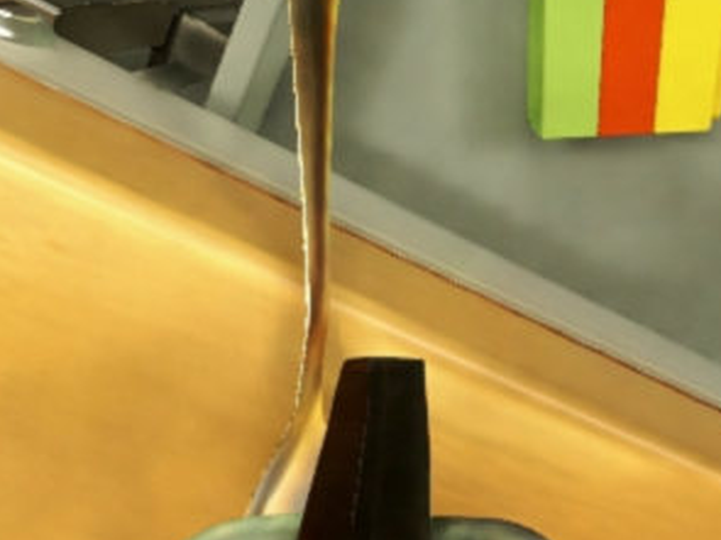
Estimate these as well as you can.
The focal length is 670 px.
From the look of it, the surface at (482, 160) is 263 mm from the camera.
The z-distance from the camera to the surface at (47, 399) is 132 mm.
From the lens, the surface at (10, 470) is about 139 mm away.
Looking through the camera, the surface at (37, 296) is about 124 mm away.
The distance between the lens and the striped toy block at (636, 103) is 220 mm.
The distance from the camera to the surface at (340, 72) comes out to 256 mm.
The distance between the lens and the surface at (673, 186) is 261 mm.
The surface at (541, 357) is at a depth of 136 mm.
